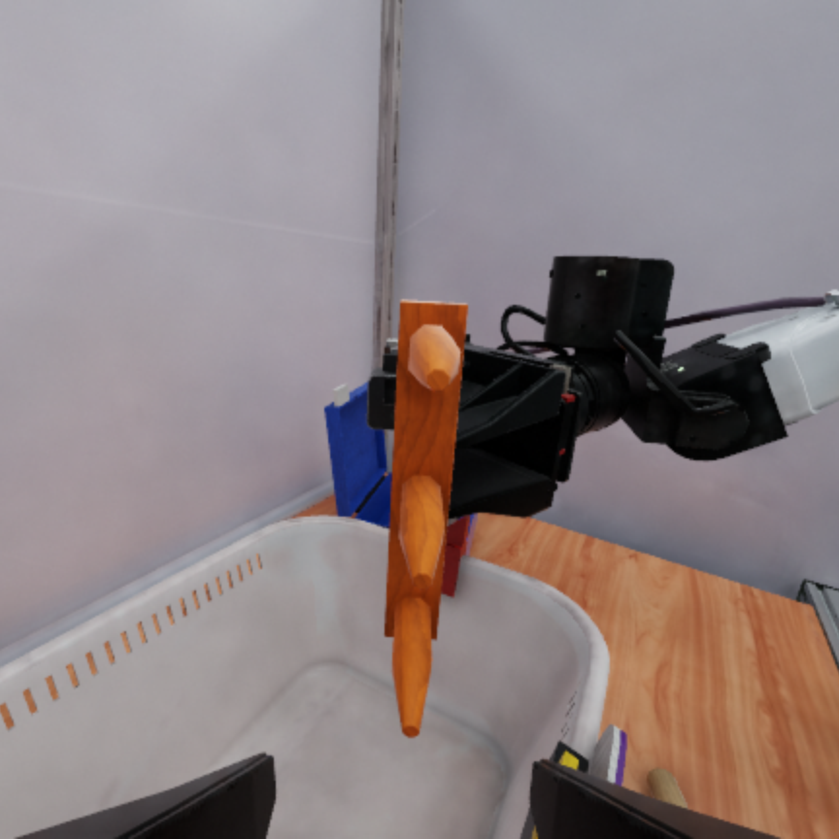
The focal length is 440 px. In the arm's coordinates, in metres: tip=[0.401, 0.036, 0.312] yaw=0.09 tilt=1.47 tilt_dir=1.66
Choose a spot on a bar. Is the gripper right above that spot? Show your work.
Bar: at (416, 511)
Going straight down, the gripper lands: below the picture
Gap right in the picture: about 0.003 m
Gap up in the picture: about 0.053 m
Picture right, in the arm's axes = (cos(yaw), sin(yaw)) = (cos(0.09), sin(0.09)) = (0.996, 0.090)
Picture up, in the arm's axes = (-sin(yaw), cos(yaw)) = (-0.090, 0.996)
Move = gap right * picture right + gap up * picture up = 0.003 * (0.996, 0.090) + 0.053 * (-0.090, 0.996) = (-0.002, 0.053) m
Goal = tip + move = (0.401, 0.036) + (-0.002, 0.053) = (0.399, 0.089) m
Distance to move = sqrt((-0.002)^2 + 0.053^2) = 0.053 m
Lined up (within 0.02 m)? 0.053 >= 0.02, so no
